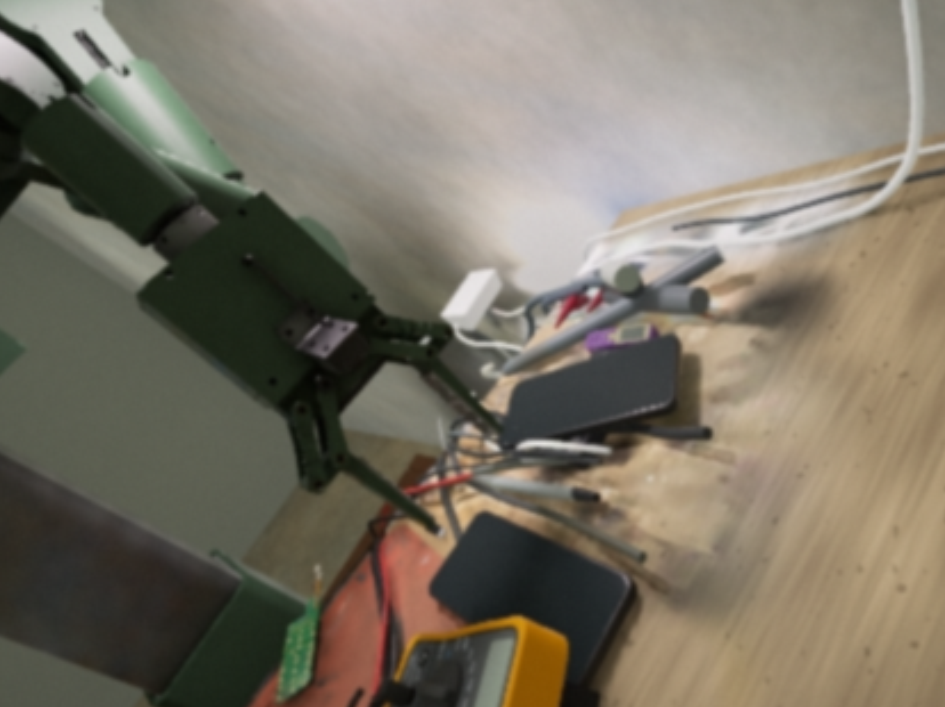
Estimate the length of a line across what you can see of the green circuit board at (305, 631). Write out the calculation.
Actual size ≈ 11.9 cm
Opposite edges: (292, 697), (319, 565)
Apparent size = sqrt((319 - 292)^2 + (697 - 565)^2) = 135 px
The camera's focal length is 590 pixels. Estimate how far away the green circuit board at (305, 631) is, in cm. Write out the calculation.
Depth = focal length * actual size / apparent size = 590 * 11.9 / 135 = 52.0 cm
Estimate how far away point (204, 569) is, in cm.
62.6
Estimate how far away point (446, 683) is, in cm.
32.1
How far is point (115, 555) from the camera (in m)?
0.571
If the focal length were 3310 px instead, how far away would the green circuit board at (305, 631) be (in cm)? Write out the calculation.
Depth = focal length * actual size / apparent size = 3310 * 11.9 / 135 = 291.8 cm
